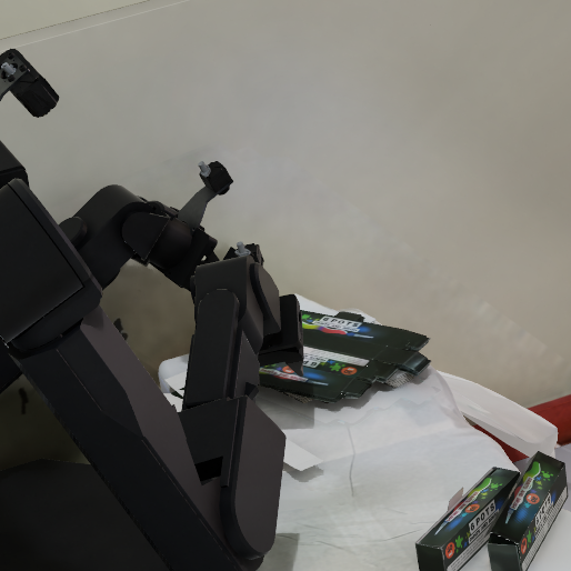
### For the log: distance between the spot at 54,188 and the finished box at 547,493? Reply in plain English.
Looks like 0.70 metres.

### How far away does the spot at 324,151 sit from the point where this was shot? Reply in plain English.
Estimated at 3.72 metres.

### how far away is the spot at 263,349 from the camera in this shot
Reply in plain English.
It's 3.38 metres away.

### Please estimate how far the spot at 100,417 lies from the spot at 472,541. Reply in plain English.
The distance is about 0.47 metres.

